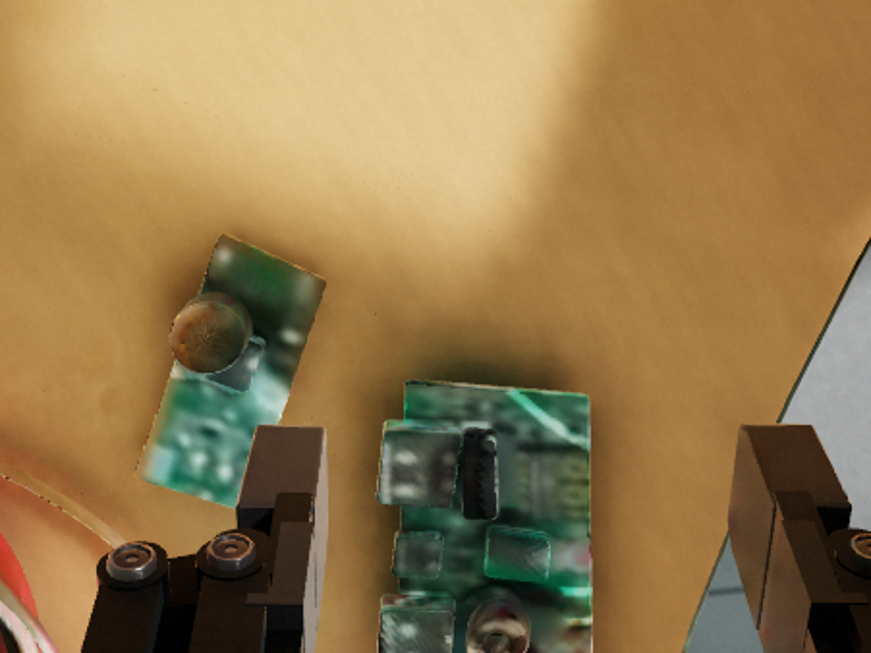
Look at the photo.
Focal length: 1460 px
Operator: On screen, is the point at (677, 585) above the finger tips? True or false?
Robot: False.
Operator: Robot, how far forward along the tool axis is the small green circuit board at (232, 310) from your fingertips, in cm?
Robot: Estimated 6.7 cm.
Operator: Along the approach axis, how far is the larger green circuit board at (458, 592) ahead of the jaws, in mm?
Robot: Estimated 57 mm.
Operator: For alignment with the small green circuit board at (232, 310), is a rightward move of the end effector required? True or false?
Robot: false
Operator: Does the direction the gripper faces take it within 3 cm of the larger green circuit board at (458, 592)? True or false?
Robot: false
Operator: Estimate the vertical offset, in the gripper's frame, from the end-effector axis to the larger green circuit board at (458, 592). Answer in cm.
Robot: Shift 6.2 cm down.
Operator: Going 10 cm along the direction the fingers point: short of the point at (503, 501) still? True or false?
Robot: false
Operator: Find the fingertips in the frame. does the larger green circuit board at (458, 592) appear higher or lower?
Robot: The larger green circuit board at (458, 592) is lower in the frame.
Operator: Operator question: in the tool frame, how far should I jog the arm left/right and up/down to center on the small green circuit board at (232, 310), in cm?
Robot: It's 4.5 cm left and 1.1 cm down.
